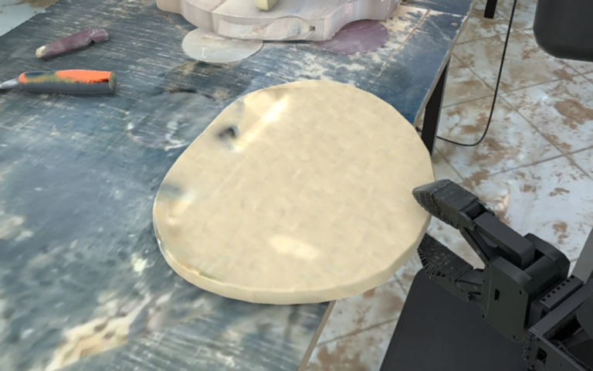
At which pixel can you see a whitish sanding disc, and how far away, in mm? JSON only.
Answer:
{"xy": [201, 45], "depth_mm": 916}

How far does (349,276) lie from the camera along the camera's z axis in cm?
55.3

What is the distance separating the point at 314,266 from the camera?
22.14 inches

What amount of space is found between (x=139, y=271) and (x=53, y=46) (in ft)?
1.552

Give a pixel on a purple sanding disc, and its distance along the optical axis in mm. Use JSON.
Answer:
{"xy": [345, 40], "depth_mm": 919}

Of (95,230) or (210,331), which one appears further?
(95,230)

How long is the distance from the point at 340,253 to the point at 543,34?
37.0 centimetres

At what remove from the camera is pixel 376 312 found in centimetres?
180.8

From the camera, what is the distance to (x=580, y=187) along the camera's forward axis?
220.4 centimetres

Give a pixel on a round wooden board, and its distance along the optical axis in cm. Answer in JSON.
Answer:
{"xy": [320, 149], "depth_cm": 69.1}

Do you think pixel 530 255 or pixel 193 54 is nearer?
pixel 530 255

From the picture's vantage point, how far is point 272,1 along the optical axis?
3.021 feet

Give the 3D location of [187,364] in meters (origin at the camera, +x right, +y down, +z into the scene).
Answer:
(-0.094, 0.154, 0.513)

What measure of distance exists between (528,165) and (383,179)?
1832 mm

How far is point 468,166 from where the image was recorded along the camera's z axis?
2.301 meters

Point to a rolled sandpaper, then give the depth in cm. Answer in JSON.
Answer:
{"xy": [76, 43], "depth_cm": 90.8}

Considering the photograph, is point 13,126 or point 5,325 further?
point 13,126

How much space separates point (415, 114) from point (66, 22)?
59.7 cm

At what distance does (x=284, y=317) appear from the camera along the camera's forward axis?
0.547 metres

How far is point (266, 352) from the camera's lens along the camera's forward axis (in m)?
0.521

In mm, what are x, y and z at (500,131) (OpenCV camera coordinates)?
(841, -221, 2460)
